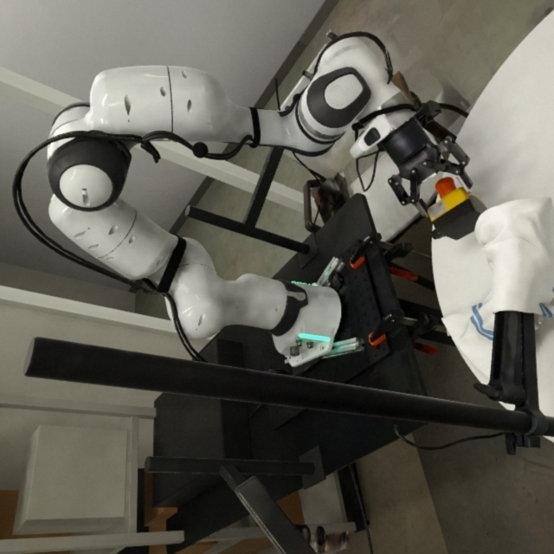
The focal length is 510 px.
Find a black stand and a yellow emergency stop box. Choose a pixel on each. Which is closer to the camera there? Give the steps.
Black stand: pixel (426, 409), depth ≈ 54.0 cm
Yellow emergency stop box: pixel (462, 219), depth ≈ 88.5 cm
Comparison: 54.0 < 88.5
Answer: black stand
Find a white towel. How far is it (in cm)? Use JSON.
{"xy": [526, 223], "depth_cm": 67.8}
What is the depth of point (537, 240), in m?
0.68
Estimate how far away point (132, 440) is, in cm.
167.4
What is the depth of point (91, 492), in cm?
154.0
